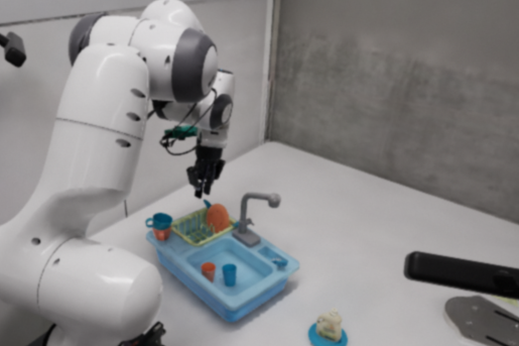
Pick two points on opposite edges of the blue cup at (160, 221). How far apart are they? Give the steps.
Actual span ~ 8.1 cm
Edges: (145, 221), (172, 221)
Span in pixels = 172 - 145 = 27 px
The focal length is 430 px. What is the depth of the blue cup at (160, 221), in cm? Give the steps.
Depth = focal length * actual span / span in pixels = 430 * 8.1 / 27 = 129.0 cm
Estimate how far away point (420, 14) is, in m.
1.494
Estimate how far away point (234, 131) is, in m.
1.856
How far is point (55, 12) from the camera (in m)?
1.047
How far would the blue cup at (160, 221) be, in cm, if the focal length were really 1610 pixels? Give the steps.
Depth = focal length * actual span / span in pixels = 1610 * 8.1 / 27 = 483.0 cm
